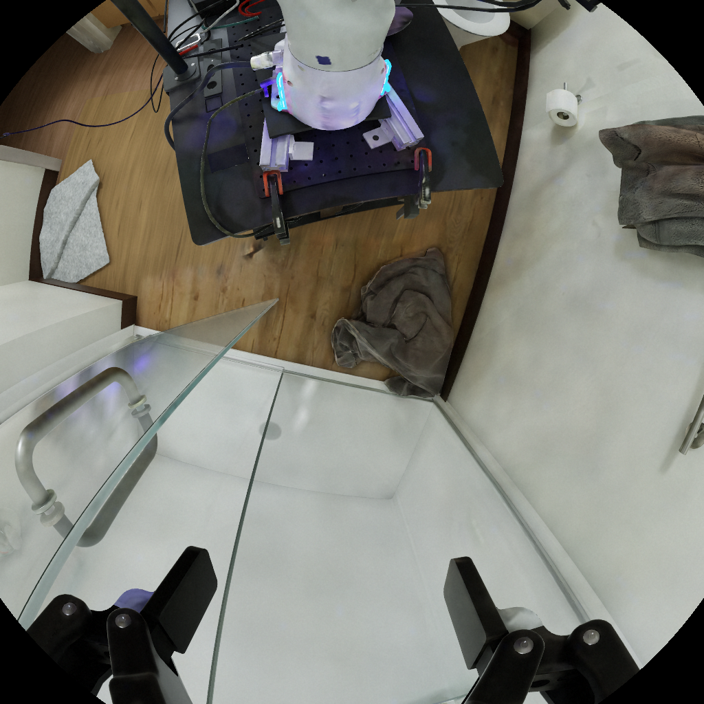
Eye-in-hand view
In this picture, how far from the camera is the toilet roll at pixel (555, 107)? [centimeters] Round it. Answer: 58 centimeters, roughly.
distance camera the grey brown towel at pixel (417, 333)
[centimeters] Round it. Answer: The grey brown towel at pixel (417, 333) sits about 124 centimeters away.
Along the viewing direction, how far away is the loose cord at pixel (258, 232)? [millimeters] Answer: I'd say 467 millimeters.
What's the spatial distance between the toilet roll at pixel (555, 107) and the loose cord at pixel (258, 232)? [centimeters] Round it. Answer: Roughly 105 centimeters in a straight line.
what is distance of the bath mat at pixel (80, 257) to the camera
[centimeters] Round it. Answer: That's 100 centimeters.
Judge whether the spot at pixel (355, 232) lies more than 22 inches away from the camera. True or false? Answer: true
